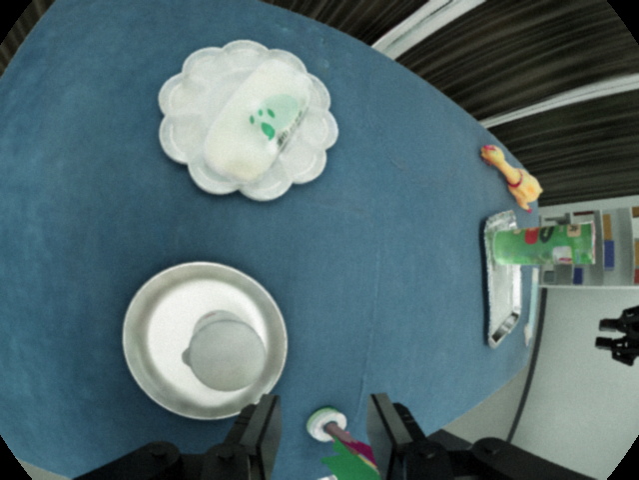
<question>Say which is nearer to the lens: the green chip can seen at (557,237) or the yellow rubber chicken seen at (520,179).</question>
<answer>The green chip can</answer>
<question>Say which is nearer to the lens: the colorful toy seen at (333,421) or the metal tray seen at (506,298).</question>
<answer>The colorful toy</answer>
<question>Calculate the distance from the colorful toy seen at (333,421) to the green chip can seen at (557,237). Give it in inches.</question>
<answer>16.8 inches</answer>
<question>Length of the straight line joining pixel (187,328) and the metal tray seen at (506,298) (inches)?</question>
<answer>22.7 inches</answer>
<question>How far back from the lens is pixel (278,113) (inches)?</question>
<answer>7.4 inches</answer>
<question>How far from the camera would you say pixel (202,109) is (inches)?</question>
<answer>7.3 inches</answer>
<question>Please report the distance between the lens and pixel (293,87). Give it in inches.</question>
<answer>7.7 inches</answer>
